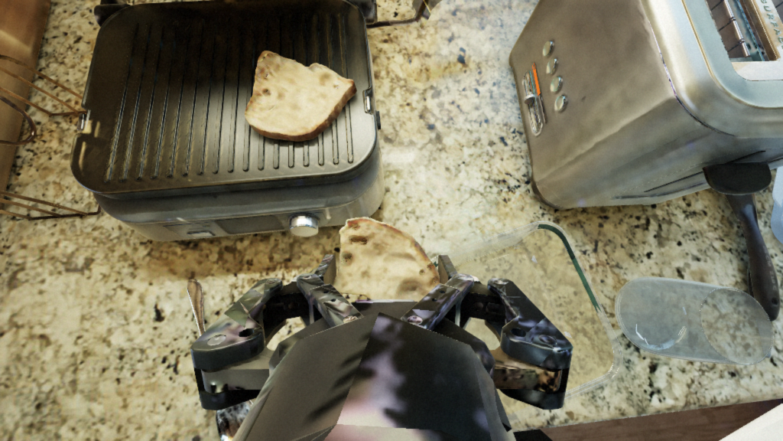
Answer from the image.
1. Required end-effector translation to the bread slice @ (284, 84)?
10 centimeters left; 15 centimeters up; 9 centimeters forward
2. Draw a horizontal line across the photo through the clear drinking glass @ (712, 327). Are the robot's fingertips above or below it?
above
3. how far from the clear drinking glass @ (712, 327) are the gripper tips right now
37 centimeters
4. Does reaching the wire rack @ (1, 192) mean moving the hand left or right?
left
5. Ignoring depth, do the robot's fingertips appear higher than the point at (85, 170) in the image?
no
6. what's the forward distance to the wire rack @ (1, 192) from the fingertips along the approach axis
6 centimeters
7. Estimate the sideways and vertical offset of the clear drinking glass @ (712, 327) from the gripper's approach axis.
35 centimeters right; 10 centimeters down
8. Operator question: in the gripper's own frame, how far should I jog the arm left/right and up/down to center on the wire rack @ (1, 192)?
37 centimeters left; 5 centimeters up
